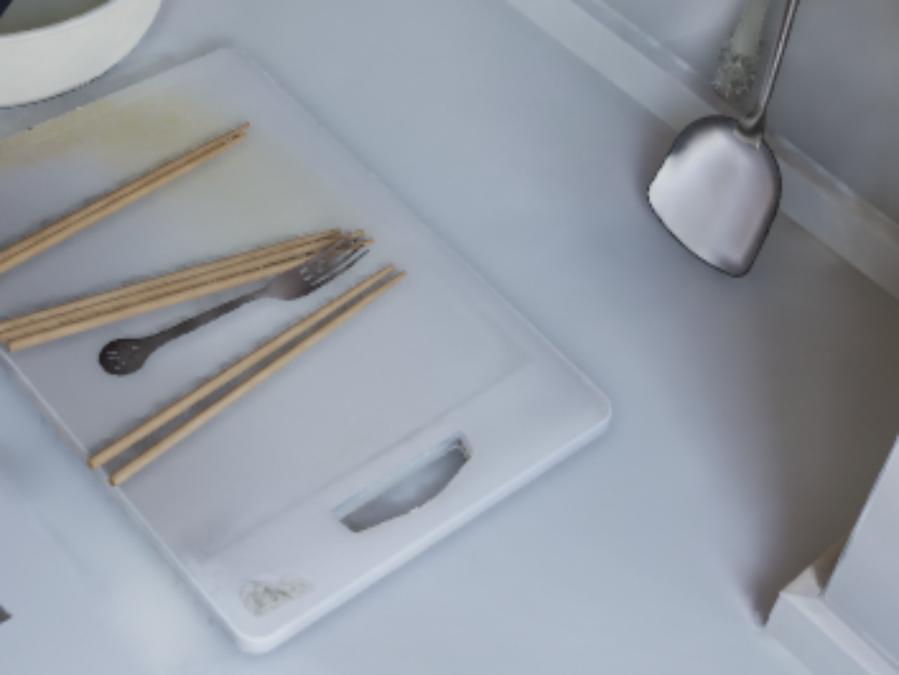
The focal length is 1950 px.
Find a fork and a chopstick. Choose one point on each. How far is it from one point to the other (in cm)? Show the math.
Fork: pixel (281, 289), depth: about 120.9 cm
Chopstick: pixel (322, 312), depth: about 119.6 cm
Gap in the image plane: about 2.9 cm
Depth gap = 120.9 - 119.6 = 1.3 cm
Distance = sqrt(gap in the image plane^2 + depth gap^2) = sqrt(2.9^2 + 1.3^2) = 3.2 cm
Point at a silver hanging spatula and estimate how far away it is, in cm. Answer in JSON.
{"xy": [729, 174], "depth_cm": 128.6}
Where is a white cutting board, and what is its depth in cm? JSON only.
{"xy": [291, 457], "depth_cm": 112.1}
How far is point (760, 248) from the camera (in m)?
1.26
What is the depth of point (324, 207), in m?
1.27
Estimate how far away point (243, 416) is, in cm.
113.7
